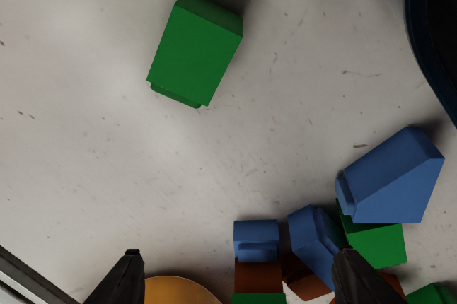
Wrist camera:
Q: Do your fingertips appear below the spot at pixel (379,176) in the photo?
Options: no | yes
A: yes
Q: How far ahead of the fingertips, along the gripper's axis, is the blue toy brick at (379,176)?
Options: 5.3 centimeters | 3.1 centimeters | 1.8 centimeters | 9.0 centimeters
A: 9.0 centimeters
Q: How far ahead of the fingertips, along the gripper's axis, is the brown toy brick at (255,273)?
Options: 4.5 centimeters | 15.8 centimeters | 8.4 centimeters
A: 8.4 centimeters
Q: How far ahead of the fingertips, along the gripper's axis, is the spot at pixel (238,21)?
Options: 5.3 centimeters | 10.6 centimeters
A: 10.6 centimeters
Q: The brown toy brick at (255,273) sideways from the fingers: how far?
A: right by 1.8 centimeters
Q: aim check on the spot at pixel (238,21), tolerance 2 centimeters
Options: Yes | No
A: No
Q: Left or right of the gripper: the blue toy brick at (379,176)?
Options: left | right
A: right
